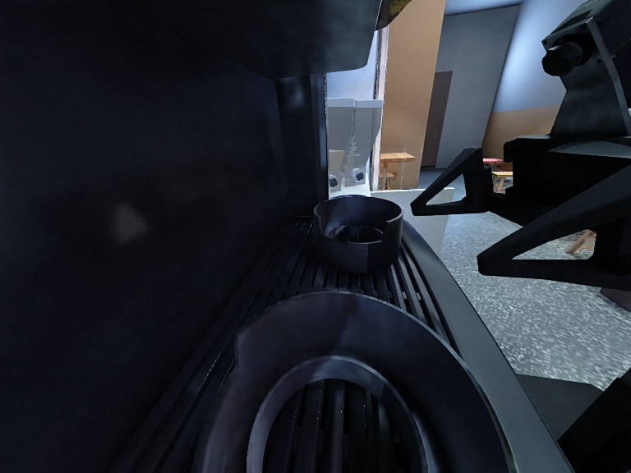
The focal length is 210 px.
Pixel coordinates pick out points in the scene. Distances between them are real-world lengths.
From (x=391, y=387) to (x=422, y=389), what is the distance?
11 mm

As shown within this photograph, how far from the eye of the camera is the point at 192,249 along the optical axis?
10.5 cm

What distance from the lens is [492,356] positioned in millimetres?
92

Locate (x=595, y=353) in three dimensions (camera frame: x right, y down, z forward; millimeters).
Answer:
(1394, 583, 1061)

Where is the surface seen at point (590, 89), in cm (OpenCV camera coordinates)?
(16.8, -9.0, 13.0)

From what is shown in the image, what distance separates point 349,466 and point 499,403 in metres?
0.058

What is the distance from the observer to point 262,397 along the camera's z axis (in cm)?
8.1

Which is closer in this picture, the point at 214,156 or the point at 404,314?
the point at 404,314

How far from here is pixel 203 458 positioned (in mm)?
53

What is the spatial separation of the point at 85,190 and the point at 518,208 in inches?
10.64

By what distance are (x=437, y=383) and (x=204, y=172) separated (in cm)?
13.3

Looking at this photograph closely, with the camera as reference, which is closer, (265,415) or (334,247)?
(265,415)

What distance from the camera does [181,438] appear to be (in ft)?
0.245

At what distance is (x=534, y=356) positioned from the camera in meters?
1.065

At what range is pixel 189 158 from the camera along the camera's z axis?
0.102 meters

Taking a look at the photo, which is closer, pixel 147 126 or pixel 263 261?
pixel 147 126

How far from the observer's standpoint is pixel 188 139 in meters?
0.101

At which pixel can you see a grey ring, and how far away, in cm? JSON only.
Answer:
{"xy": [380, 219], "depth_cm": 19.5}
